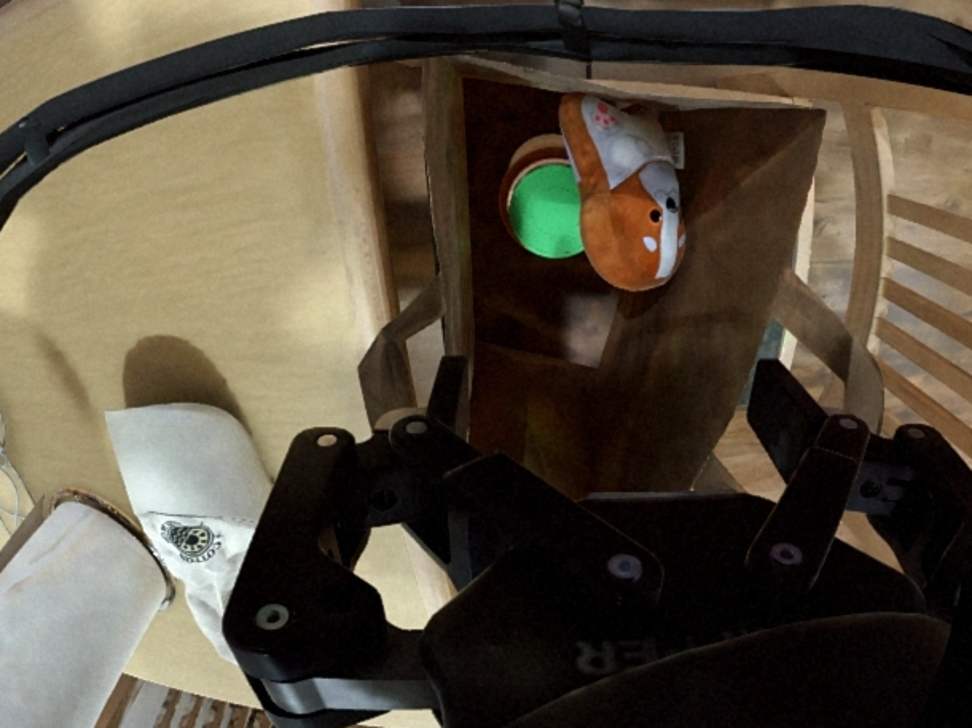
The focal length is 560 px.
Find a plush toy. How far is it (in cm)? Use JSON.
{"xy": [615, 140], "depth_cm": 33.6}
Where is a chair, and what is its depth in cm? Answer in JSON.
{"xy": [874, 152], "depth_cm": 45.9}
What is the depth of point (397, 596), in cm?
40.9
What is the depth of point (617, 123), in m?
0.34
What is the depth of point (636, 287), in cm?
36.5
